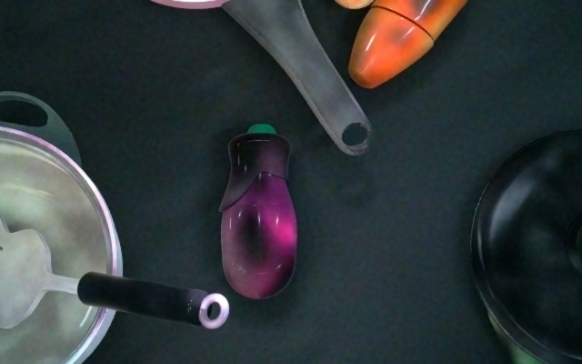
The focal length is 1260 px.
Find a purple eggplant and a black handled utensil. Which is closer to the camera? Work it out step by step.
Purple eggplant: at (252, 203), depth ≈ 54.7 cm
Black handled utensil: at (175, 303), depth ≈ 47.2 cm
Comparison: 47.2 < 54.7
Answer: black handled utensil
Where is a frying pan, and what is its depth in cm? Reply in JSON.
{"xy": [314, 82], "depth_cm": 54.5}
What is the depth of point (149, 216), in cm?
57.4
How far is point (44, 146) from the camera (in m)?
0.524
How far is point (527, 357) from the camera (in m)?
0.554
